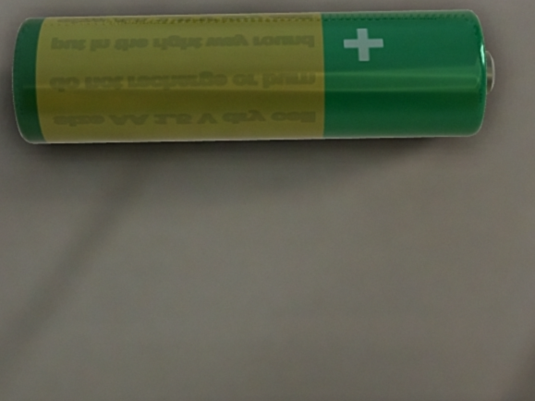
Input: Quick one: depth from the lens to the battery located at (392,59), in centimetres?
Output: 11 centimetres
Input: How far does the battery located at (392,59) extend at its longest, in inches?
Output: 2 inches
